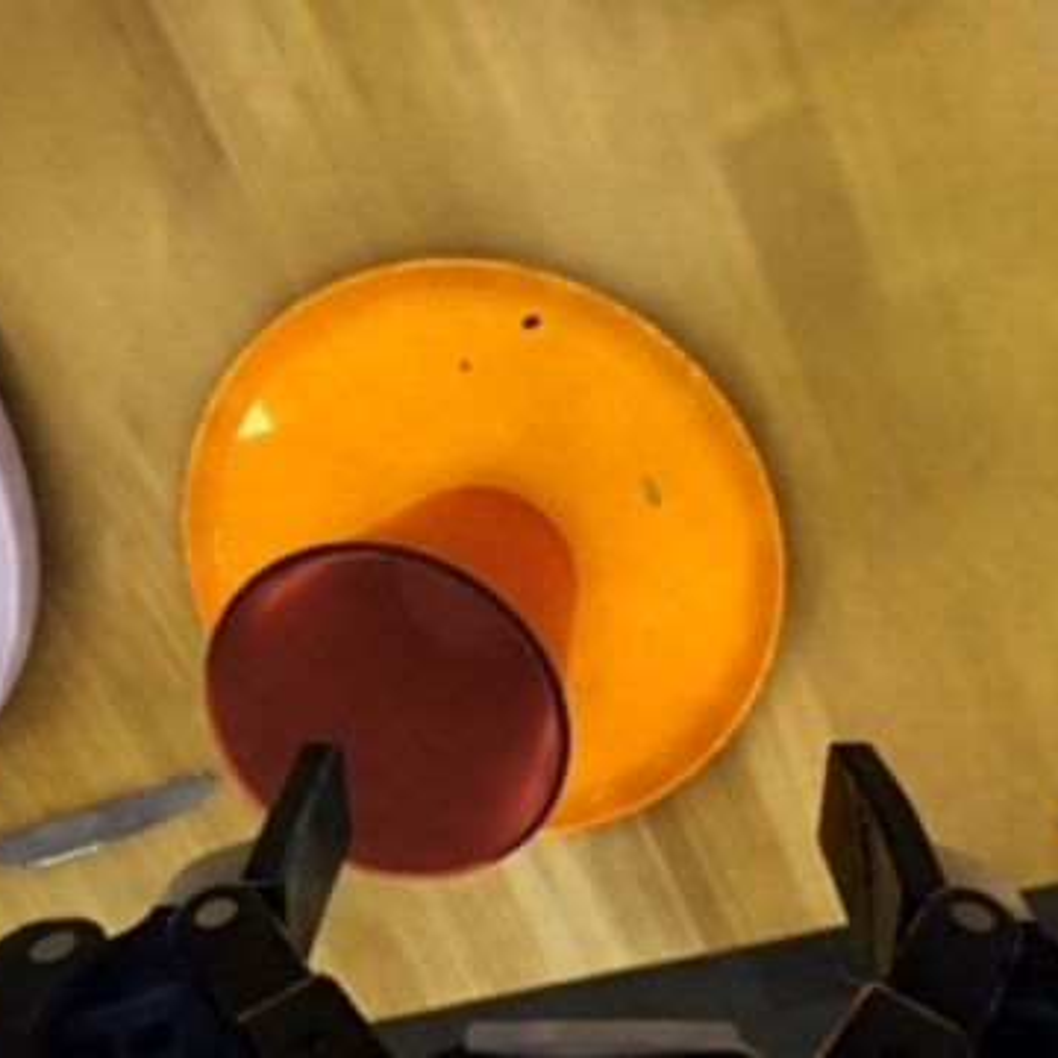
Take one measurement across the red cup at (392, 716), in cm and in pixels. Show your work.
Physical span ≈ 8.2 cm
Opposite edges: (392, 515), (392, 878)
Span in the image = 878 − 515 = 363 px
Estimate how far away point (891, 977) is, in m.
0.112
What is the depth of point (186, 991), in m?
0.116
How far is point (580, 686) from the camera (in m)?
0.278
